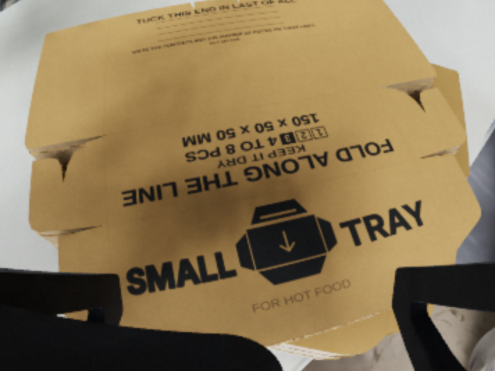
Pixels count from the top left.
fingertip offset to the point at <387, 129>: Right by 6.9 centimeters; up by 5.1 centimeters; forward by 8.5 centimeters.
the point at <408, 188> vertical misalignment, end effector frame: Up by 2.3 centimeters.
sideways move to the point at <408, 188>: Right by 7.4 centimeters.
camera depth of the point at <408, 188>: 17.0 centimeters.
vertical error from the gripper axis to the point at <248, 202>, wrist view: Up by 1.9 centimeters.
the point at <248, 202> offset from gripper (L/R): Left by 0.4 centimeters.
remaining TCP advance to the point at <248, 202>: 5.7 centimeters.
